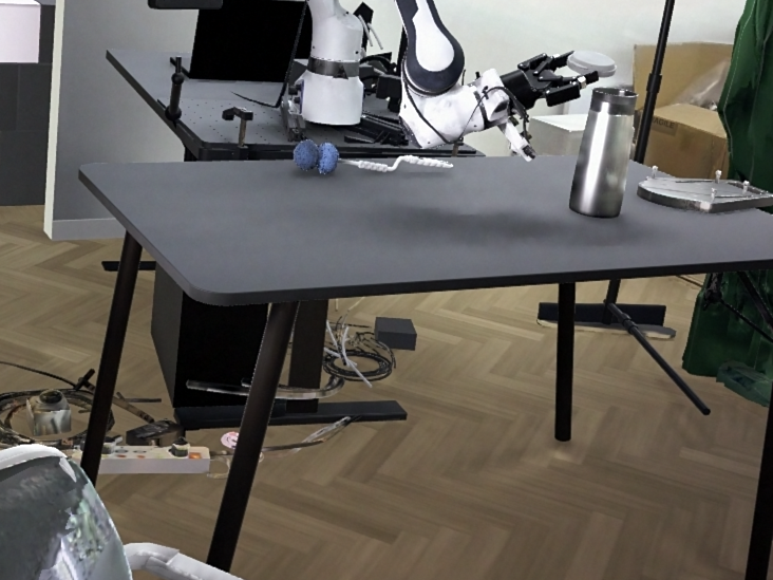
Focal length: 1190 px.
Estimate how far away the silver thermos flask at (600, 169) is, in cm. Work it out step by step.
Real size ≈ 24.5 cm
Edges: (592, 217), (616, 88)
Apparent size = √((616 - 592)² + (217 - 88)²) = 131 px
Distance = focal length × real size / apparent size = 1190 × 24.5 / 131 = 222.6 cm
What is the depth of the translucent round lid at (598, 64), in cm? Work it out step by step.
Real size ≈ 8.5 cm
Edges: (568, 58), (616, 68)
Apparent size = √((616 - 568)² + (68 - 58)²) = 49 px
Distance = focal length × real size / apparent size = 1190 × 8.5 / 49 = 206.4 cm
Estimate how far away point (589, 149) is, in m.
2.172
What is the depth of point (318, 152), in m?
2.305
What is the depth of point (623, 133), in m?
2.150
